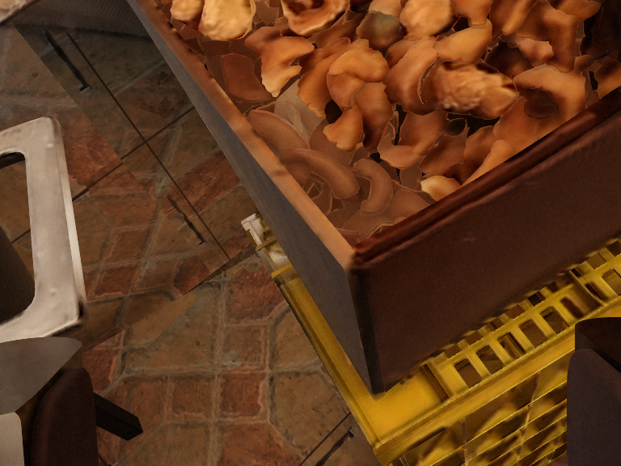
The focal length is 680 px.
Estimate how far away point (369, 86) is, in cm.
38.3
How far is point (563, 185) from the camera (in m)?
0.333
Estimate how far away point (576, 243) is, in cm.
42.5
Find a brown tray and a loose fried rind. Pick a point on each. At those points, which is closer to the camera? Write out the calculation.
Brown tray: at (488, 238), depth ≈ 33.3 cm
Loose fried rind: at (466, 86), depth ≈ 38.2 cm
Compare the depths: 33.3 < 38.2
Closer to the camera: brown tray
